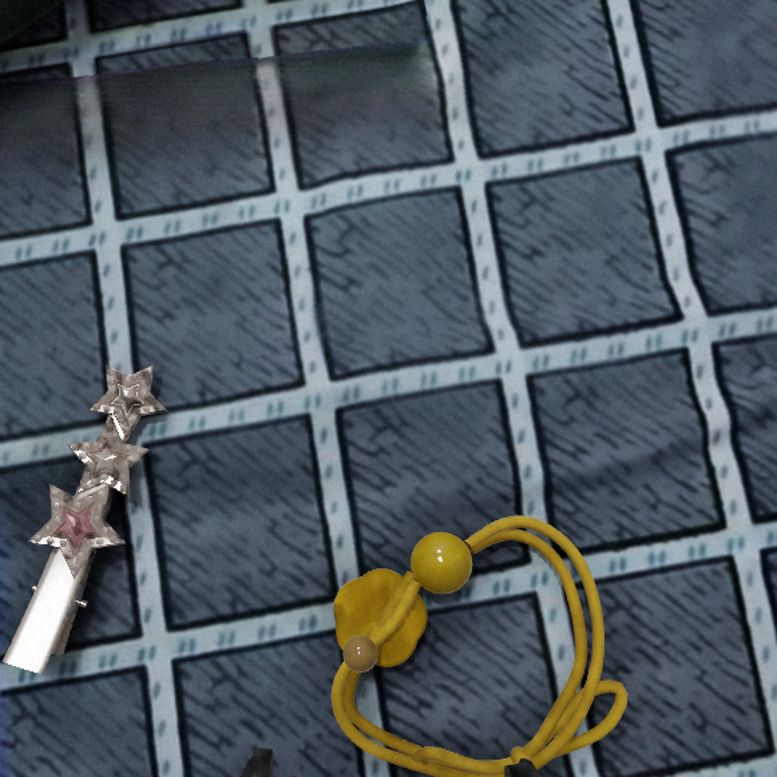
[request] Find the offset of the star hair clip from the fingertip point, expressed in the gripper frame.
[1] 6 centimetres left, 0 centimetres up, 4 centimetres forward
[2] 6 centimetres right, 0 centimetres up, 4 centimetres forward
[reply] 1
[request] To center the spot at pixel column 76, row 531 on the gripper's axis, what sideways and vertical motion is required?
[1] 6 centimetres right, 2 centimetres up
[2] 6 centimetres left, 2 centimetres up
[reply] 2
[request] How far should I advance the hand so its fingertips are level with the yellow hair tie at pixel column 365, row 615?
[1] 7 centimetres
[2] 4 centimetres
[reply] 2
